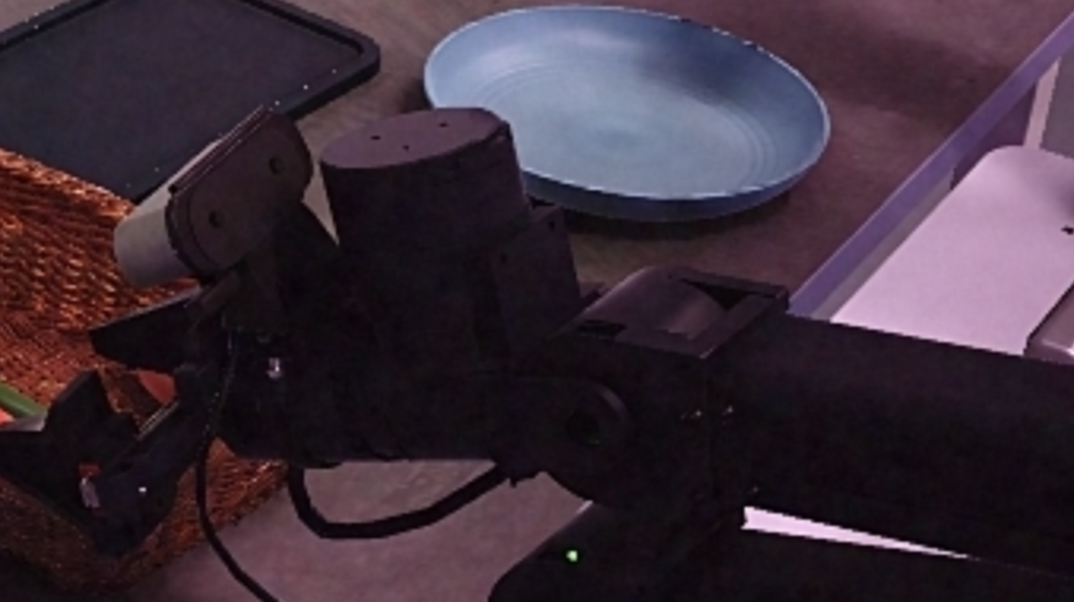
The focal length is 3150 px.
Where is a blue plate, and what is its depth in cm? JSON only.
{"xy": [584, 99], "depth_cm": 162.4}
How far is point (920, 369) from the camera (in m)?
0.953
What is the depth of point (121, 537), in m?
1.075
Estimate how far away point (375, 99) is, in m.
1.622
